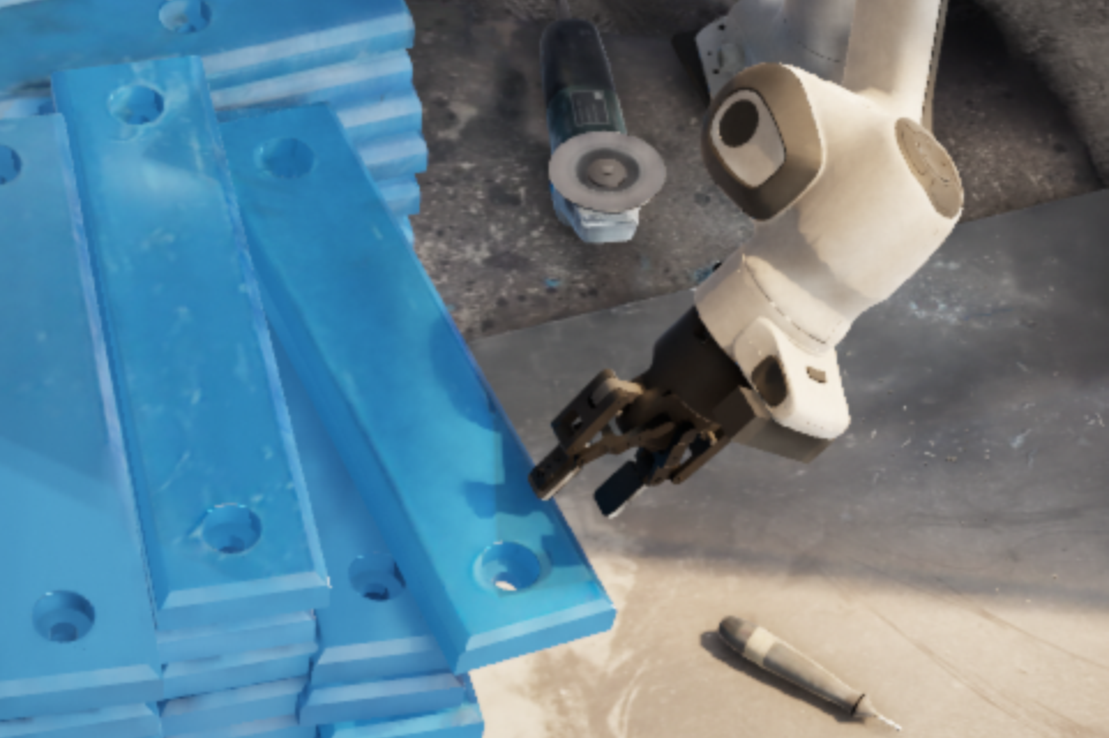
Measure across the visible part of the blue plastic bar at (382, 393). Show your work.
Actual size: about 11.6 cm
Endpoints: (324, 424), (468, 348)
Apparent size = sqrt((468 - 324)^2 + (424 - 348)^2) = 163 px
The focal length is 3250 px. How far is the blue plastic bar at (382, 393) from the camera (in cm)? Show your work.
Depth = focal length * actual size / apparent size = 3250 * 11.6 / 163 = 231.3 cm
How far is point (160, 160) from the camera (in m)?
2.311
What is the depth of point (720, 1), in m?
2.929
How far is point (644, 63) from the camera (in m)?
2.876
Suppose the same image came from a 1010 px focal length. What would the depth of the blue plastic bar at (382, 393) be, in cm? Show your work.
Depth = focal length * actual size / apparent size = 1010 * 11.6 / 163 = 71.9 cm
